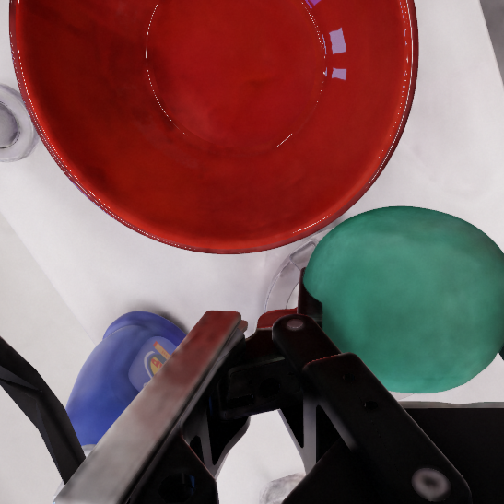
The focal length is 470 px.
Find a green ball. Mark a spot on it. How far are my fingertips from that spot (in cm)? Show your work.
Where the fingertips would meet: at (398, 286), depth ≈ 17.1 cm
Green ball: at (413, 278), depth ≈ 12.7 cm
Forward = object depth - fingertip depth = 12.7 - 17.1 = -4.4 cm
Right of the fingertips ≈ -0.5 cm
Down from the fingertips ≈ -0.7 cm
Distance = √(forward² + right² + down²) = √((-4.4)² + (-0.5)² + (-0.7)²) = 4.5 cm
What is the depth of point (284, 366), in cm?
11.7
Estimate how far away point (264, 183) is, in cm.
23.7
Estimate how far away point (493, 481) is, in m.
0.078
